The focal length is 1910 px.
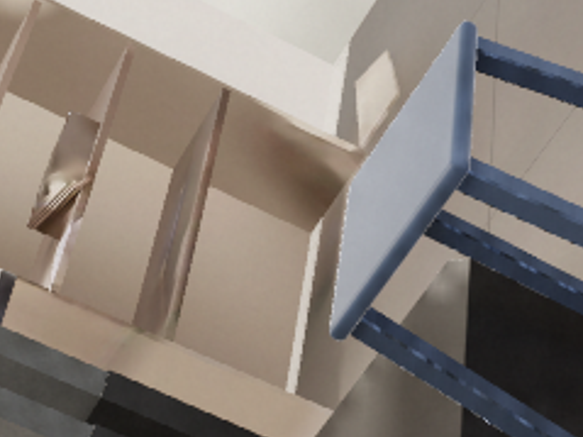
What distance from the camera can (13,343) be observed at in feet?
7.638

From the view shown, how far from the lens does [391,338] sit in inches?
81.80

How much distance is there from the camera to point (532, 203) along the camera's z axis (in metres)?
1.940

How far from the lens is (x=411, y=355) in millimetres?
2085

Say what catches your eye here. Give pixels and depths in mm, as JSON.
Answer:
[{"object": "stool", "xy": [437, 159], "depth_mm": 1974}]

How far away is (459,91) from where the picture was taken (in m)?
2.021

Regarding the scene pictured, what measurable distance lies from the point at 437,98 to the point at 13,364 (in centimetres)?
61.9

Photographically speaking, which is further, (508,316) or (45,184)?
(45,184)

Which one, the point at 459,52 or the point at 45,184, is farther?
the point at 45,184

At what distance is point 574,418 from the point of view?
2.287 metres

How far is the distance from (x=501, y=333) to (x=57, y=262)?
1366mm

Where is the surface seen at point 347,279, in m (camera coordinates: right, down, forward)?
(0.062, 0.067, 2.102)

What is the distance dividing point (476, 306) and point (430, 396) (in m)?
0.126

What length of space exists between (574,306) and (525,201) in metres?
0.456

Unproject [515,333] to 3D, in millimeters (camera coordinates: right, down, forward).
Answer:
(277, 142, 2352)

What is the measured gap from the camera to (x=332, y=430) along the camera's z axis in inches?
104.35

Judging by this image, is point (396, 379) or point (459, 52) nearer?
point (459, 52)

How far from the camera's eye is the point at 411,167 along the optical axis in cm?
206.0
